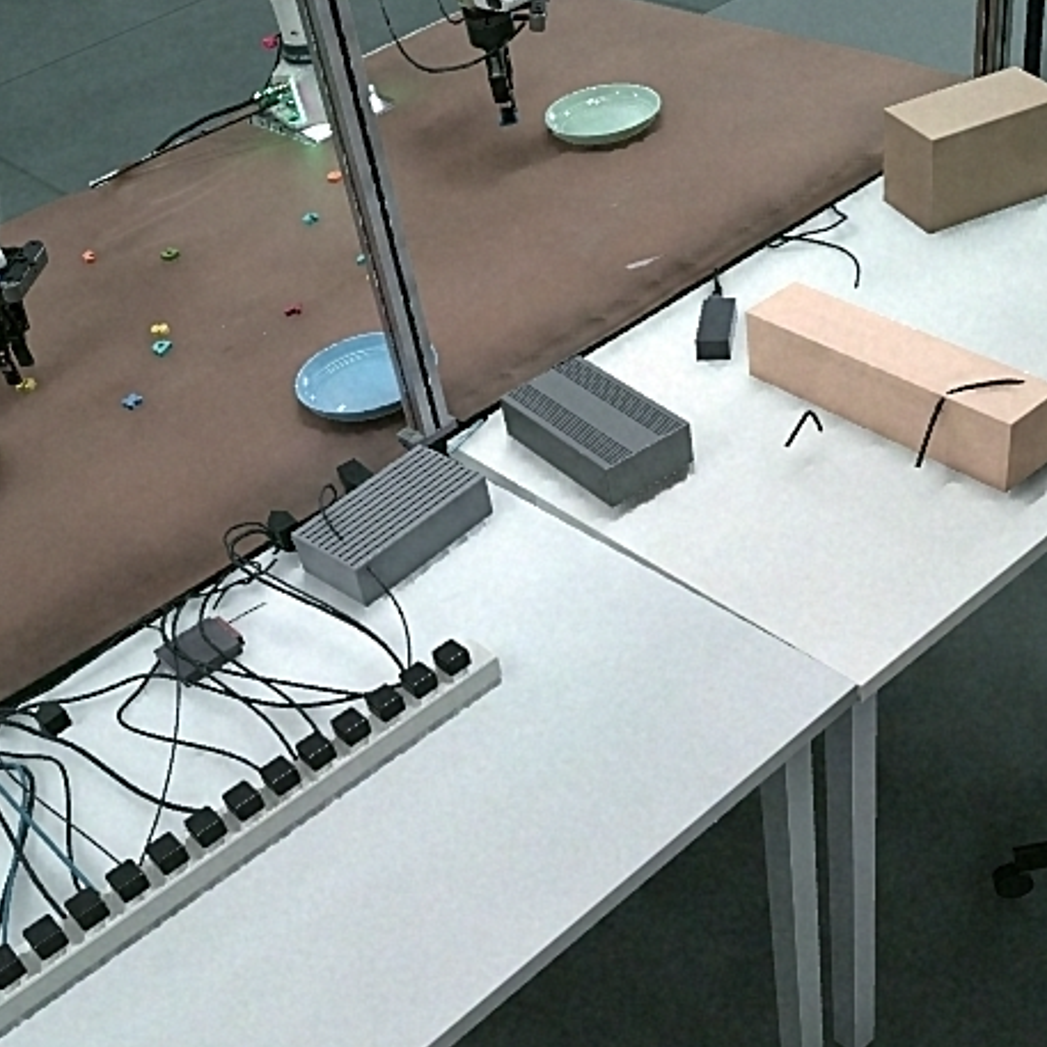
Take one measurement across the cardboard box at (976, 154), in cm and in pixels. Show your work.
True span ≈ 19.2 cm
Edge pixels: (953, 84), (996, 213)
Span in the image = √((996 − 953)² + (213 − 84)²) = 136 px
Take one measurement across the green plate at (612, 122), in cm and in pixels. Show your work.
True span ≈ 19.4 cm
Edge pixels: (545, 114), (657, 114)
Span in the image = 657 − 545 = 112 px
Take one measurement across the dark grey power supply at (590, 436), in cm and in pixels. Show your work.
True span ≈ 14.2 cm
Edge pixels: (565, 473), (628, 384)
Span in the image = √((628 − 565)² + (473 − 384)²) = 109 px
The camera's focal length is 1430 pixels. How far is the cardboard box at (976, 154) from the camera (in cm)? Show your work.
Distance from the camera = focal length × true span ÷ span in the image = 1430 × 19.2 ÷ 136 = 201.9 cm
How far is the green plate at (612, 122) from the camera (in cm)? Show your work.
Distance from the camera = focal length × true span ÷ span in the image = 1430 × 19.4 ÷ 112 = 247.7 cm
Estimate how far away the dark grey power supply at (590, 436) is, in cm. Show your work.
Distance from the camera = focal length × true span ÷ span in the image = 1430 × 14.2 ÷ 109 = 186.3 cm
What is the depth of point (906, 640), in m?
1.477
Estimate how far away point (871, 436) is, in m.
1.730
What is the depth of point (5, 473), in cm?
196.1
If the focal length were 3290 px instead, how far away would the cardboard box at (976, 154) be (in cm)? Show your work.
Distance from the camera = focal length × true span ÷ span in the image = 3290 × 19.2 ÷ 136 = 464.5 cm
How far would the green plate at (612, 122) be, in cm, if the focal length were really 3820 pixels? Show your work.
Distance from the camera = focal length × true span ÷ span in the image = 3820 × 19.4 ÷ 112 = 661.7 cm
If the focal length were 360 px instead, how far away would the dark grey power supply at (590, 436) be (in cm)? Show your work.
Distance from the camera = focal length × true span ÷ span in the image = 360 × 14.2 ÷ 109 = 46.9 cm
